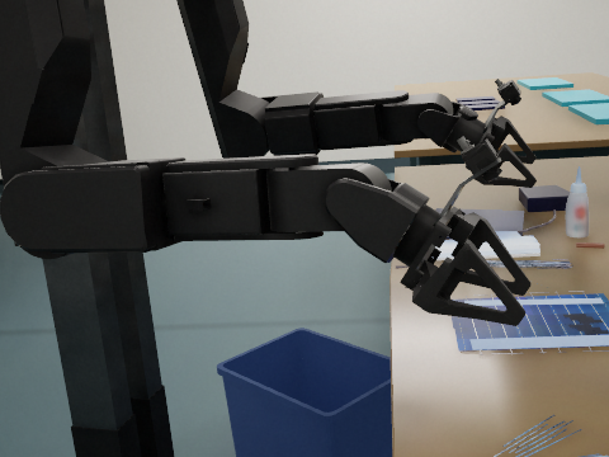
Q: How far is the blue solar cell panel at (530, 325) away from the white strip at (596, 340)? [inches]
A: 3.4 in
Q: the camera and the point at (185, 216) less than 50 in apart? Return a boolean.
A: true
Q: From the camera's viewpoint, is the point at (147, 399) closer in than the blue solar cell panel at (530, 325)? Return a boolean.
A: false
Q: What's the z-distance of the white strip at (596, 340) from the camera? [inches]
A: 34.8 in
Q: Find the depth of the point at (514, 216). [inches]
A: 56.9 in
Q: For the log: distance between the point at (123, 390) and the point at (223, 15)? [inches]
A: 23.2 in
Q: What depth does the camera see the point at (123, 390) at? [inches]
A: 43.8 in
Q: How far into the scene is the point at (58, 277), counting from the camera? [inches]
A: 41.4 in
